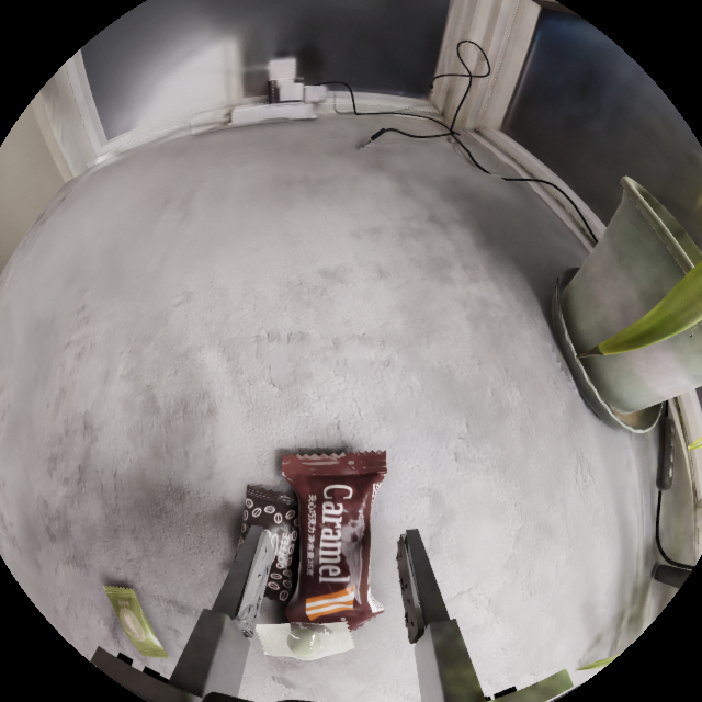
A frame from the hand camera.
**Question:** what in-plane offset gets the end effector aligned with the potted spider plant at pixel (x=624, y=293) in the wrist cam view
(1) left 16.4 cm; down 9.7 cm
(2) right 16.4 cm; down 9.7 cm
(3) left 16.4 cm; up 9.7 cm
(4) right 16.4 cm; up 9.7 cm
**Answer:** (4)

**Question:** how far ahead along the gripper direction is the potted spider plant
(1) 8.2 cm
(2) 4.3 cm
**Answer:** (2)

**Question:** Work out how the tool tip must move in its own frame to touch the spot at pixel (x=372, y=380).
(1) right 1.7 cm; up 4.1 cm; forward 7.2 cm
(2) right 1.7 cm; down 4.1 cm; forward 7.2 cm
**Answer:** (1)

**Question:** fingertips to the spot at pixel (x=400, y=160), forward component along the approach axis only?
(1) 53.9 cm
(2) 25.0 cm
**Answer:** (2)

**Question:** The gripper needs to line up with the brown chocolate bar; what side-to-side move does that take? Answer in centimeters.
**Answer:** Left 0.2 cm

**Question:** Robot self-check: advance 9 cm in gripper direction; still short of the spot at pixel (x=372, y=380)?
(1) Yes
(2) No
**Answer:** (2)

